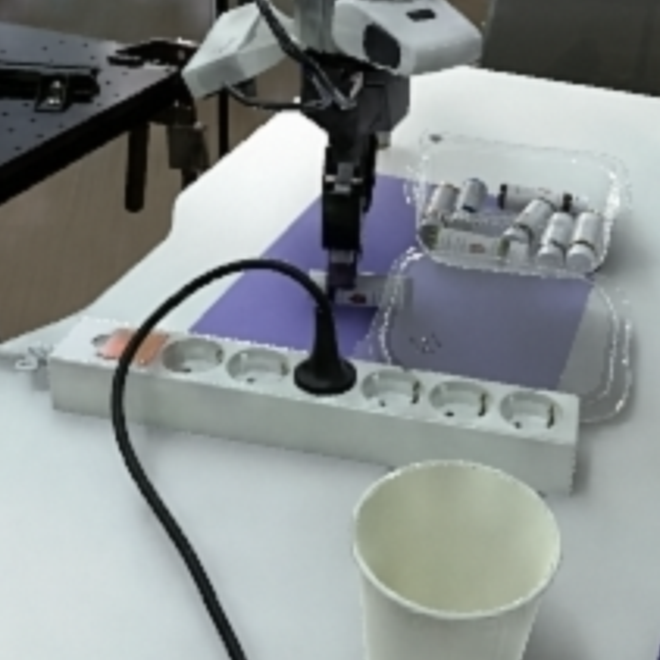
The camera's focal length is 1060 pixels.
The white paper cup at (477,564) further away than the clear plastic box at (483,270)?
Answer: no
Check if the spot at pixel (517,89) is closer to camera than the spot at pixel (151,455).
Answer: no
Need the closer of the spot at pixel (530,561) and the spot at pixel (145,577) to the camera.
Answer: the spot at pixel (530,561)
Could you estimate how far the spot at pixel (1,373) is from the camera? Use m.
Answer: 0.721 metres
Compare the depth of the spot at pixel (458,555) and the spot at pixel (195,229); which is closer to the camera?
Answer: the spot at pixel (458,555)
